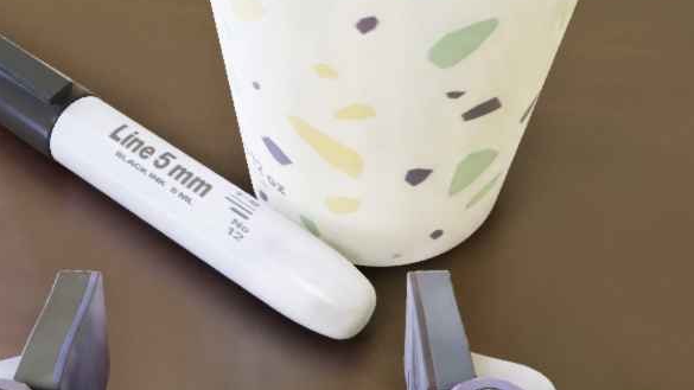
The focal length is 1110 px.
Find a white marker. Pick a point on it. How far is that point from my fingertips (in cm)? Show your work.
Where the fingertips would meet: pixel (255, 308), depth ≈ 19.7 cm
White marker: pixel (185, 200), depth ≈ 24.0 cm
Ahead = object depth - fingertip depth = 24.0 - 19.7 = 4.3 cm
Right of the fingertips ≈ -1.7 cm
Down from the fingertips ≈ -2.2 cm
Distance = √(ahead² + right² + down²) = √(4.3² + (-1.7)² + (-2.2)²) = 5.1 cm
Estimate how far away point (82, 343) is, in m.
0.172
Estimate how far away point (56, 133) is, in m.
0.254
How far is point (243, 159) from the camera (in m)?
0.269
